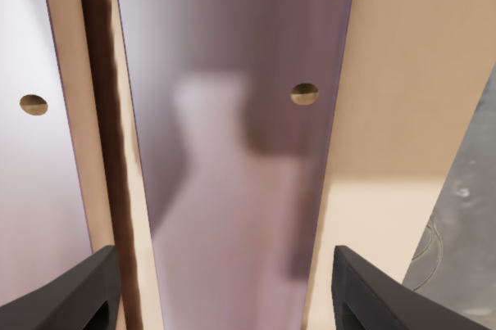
pixel (376, 255) camera distance: 186 mm
L/R of pixel (426, 174) w.r.t. gripper: right
pixel (119, 91) along-axis offset from the fingertips: 9 mm
pixel (119, 91) lateral side relative to the gripper: left
forward gap from the jaw tips along the approach axis to pixel (426, 174): 18 mm
pixel (376, 255) lateral position vs fingertips: right by 47 mm
